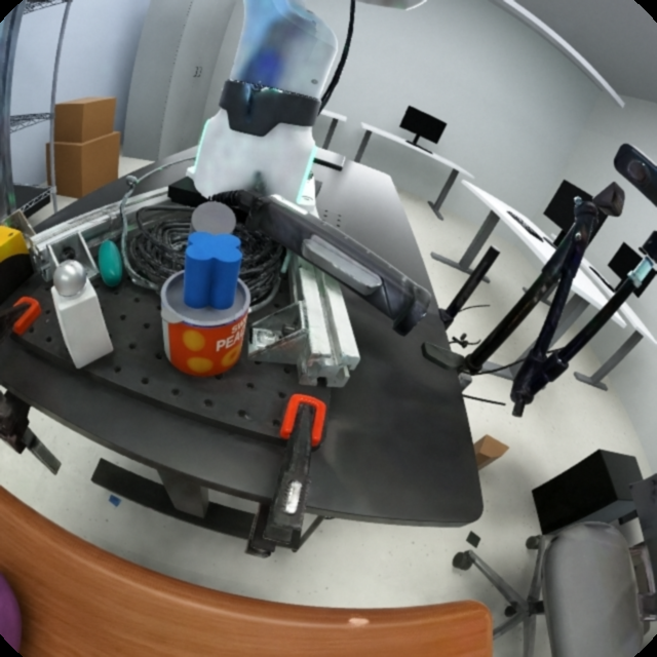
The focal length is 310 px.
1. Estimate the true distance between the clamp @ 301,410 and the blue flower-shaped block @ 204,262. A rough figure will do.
12 cm.
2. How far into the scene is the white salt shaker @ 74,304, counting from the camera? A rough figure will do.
15 cm.
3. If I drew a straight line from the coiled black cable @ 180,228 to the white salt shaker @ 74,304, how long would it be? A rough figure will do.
18 cm.
